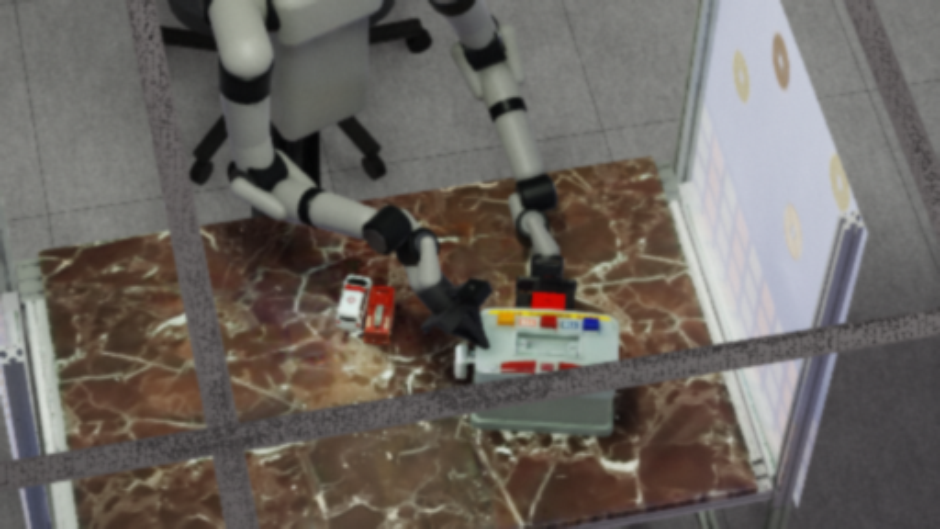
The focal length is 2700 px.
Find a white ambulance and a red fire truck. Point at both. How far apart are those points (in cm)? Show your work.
White ambulance: at (351, 318), depth: about 455.9 cm
Red fire truck: at (375, 324), depth: about 453.2 cm
Difference across the image: about 4.2 cm
Depth difference = 455.9 - 453.2 = 2.7 cm
Distance = sqrt(difference across the image^2 + depth difference^2) = sqrt(4.2^2 + 2.7^2) = 5.0 cm
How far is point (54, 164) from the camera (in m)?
5.727
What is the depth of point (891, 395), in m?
5.450
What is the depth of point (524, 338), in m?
4.415
